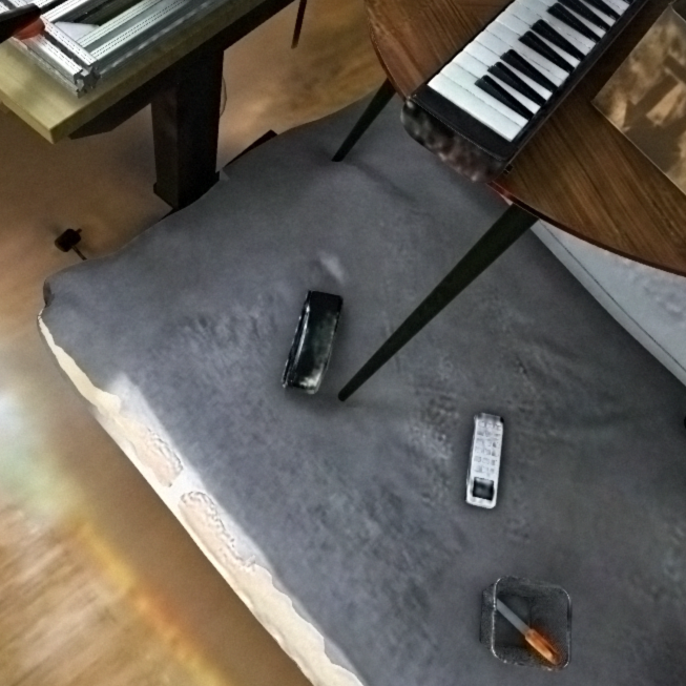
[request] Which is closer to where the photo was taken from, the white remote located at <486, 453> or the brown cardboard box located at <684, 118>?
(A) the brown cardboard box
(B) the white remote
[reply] A
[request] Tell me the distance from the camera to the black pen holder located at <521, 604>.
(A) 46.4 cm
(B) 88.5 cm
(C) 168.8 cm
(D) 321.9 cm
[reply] B
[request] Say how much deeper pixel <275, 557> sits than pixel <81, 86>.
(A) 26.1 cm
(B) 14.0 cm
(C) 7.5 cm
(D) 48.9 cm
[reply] B
